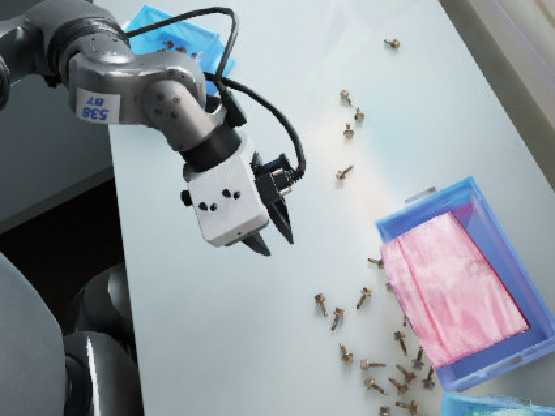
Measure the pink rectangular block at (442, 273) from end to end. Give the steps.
Actual size ≈ 10.6 cm
Edge pixels: (417, 225), (483, 349)
Apparent size = √((483 − 417)² + (349 − 225)²) = 140 px
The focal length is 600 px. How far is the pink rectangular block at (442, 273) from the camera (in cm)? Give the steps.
Distance from the camera = focal length × actual size / apparent size = 600 × 10.6 / 140 = 45.4 cm
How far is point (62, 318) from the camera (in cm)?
158.5
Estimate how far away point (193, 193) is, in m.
0.46
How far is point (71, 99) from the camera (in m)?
0.45
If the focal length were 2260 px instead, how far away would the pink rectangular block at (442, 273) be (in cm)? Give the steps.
Distance from the camera = focal length × actual size / apparent size = 2260 × 10.6 / 140 = 171.1 cm
